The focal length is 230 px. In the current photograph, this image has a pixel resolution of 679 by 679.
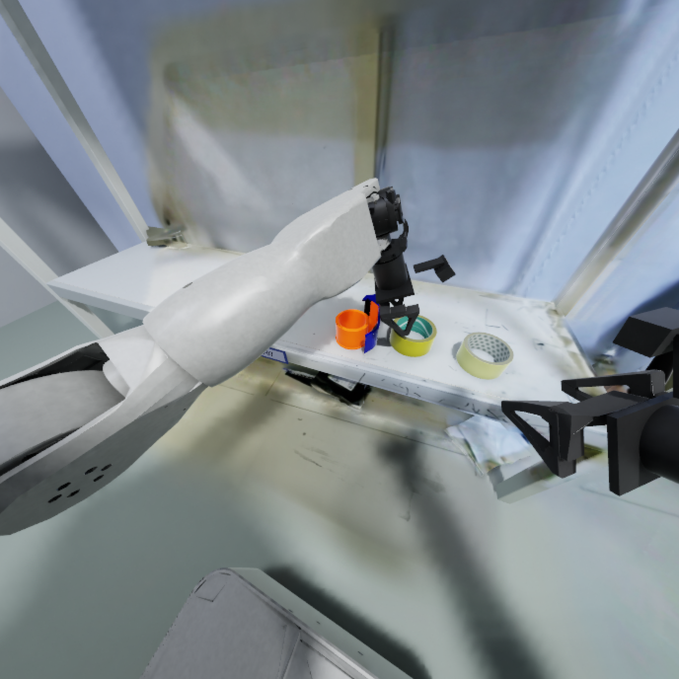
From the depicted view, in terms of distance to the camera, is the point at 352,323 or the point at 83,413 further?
the point at 352,323

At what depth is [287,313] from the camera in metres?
0.247

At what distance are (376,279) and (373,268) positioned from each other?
2.3 centimetres

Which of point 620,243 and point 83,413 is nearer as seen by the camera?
point 83,413

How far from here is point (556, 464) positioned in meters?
0.205

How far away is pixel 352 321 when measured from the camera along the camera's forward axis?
0.536 m

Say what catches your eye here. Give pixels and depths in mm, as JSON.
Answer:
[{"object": "pale yellow tape roll", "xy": [477, 364], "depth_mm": 432}, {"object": "metal rack post", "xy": [616, 231], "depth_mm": 461}, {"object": "white flat package", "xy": [474, 438], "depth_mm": 794}]

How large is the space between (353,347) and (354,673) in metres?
0.491

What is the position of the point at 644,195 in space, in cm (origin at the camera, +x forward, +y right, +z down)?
(41.5, 57.9, -27.7)

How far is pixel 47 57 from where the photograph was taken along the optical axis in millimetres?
617

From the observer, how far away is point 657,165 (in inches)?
15.64

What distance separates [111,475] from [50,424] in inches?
3.49

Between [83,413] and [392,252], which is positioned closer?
[83,413]

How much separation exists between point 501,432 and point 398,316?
0.727m

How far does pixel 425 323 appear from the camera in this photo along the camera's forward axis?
50.9cm

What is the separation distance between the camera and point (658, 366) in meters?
0.710

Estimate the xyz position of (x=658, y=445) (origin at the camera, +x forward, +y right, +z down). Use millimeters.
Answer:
(169, 236, 76)

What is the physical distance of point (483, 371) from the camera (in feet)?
1.424
